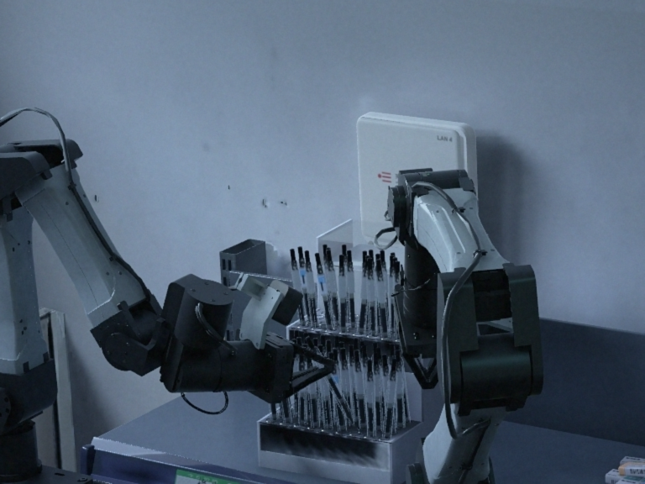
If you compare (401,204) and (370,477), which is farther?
(370,477)

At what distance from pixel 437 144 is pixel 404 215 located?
545 millimetres

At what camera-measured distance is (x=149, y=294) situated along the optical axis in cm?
273.2

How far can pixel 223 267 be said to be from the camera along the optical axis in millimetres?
3208

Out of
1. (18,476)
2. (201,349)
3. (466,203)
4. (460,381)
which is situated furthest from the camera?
(18,476)

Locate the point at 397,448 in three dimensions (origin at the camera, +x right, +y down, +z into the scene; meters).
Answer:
(0.088, 0.240, 2.799)

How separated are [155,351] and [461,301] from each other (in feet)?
1.775

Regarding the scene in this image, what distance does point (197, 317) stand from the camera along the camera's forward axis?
2.629m

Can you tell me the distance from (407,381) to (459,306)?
59.7 centimetres

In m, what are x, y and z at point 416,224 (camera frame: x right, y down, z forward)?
(0.096, -0.017, 2.434)

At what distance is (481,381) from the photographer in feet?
7.435

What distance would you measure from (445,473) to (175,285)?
1.317 ft

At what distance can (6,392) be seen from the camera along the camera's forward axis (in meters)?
2.799

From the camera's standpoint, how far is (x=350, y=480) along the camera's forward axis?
2828 mm

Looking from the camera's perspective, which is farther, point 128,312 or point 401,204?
point 128,312

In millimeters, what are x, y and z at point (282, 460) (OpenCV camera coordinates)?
(-48, 261, 2870)

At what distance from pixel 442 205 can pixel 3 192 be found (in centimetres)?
56.8

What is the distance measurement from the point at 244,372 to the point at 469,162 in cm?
46.4

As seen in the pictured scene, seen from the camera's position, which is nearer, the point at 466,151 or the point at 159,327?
the point at 159,327

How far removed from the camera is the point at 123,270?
2.718m

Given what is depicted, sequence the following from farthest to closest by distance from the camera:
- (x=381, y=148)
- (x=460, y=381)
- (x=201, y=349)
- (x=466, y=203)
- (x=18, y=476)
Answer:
1. (x=381, y=148)
2. (x=18, y=476)
3. (x=201, y=349)
4. (x=466, y=203)
5. (x=460, y=381)

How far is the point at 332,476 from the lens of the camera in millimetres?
2839

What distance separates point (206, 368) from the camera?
267.8 cm
